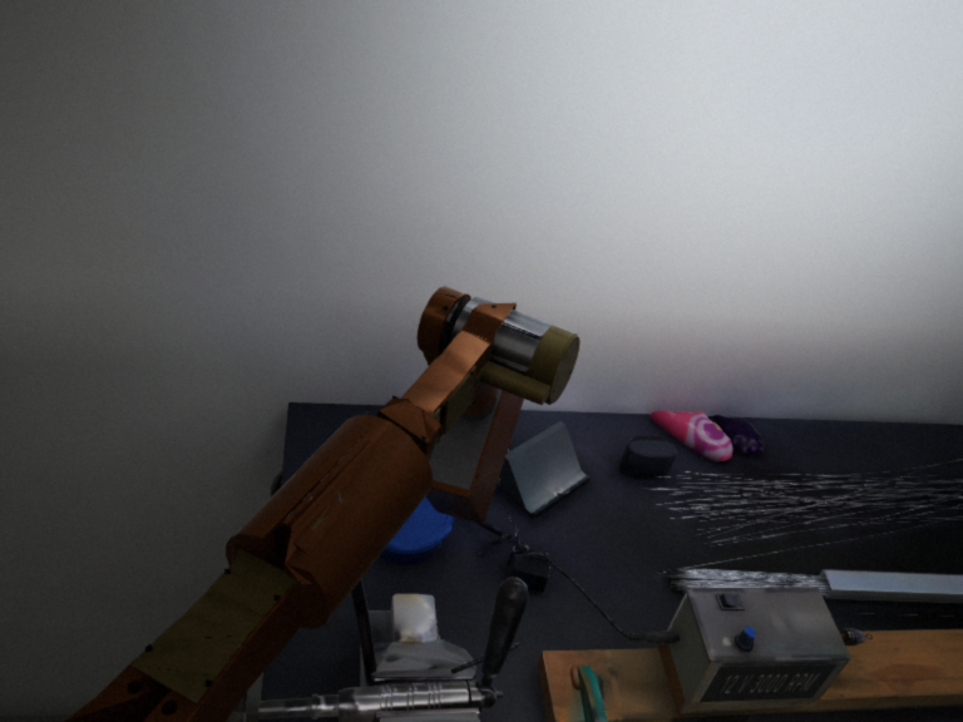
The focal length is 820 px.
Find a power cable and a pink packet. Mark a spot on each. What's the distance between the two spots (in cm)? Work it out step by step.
Power cable: at (670, 637), depth ≈ 70.1 cm
Pink packet: at (710, 441), depth ≈ 97.8 cm
Offset in the image plane ≈ 17.8 cm
Depth offset = 97.8 - 70.1 = 27.7 cm
Distance = sqrt(offset in the image plane^2 + depth offset^2) = sqrt(17.8^2 + 27.7^2) = 32.9 cm
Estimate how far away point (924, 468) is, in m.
1.036
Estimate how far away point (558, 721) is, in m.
0.684
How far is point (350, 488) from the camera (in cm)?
39.6
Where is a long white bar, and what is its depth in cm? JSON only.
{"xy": [938, 585], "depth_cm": 86.8}
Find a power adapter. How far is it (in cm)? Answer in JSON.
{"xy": [539, 568], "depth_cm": 79.9}
